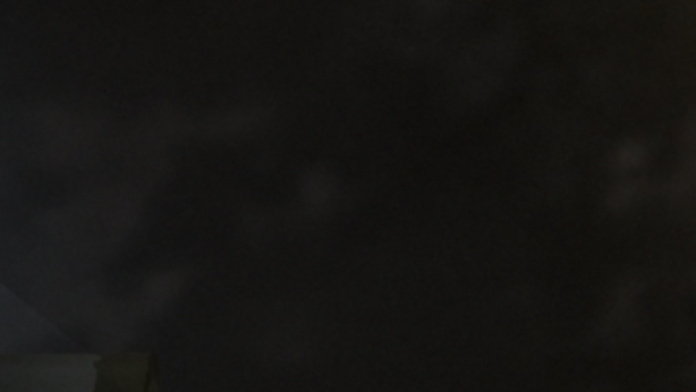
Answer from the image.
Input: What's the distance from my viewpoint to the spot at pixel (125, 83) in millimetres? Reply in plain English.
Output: The spot at pixel (125, 83) sits about 273 millimeters away.
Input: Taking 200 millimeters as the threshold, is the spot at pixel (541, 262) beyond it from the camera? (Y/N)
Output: Y
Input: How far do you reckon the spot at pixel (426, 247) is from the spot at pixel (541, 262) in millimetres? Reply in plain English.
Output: Best guess: 20 millimeters.
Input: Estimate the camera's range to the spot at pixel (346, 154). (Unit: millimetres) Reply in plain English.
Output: Roughly 283 millimeters.
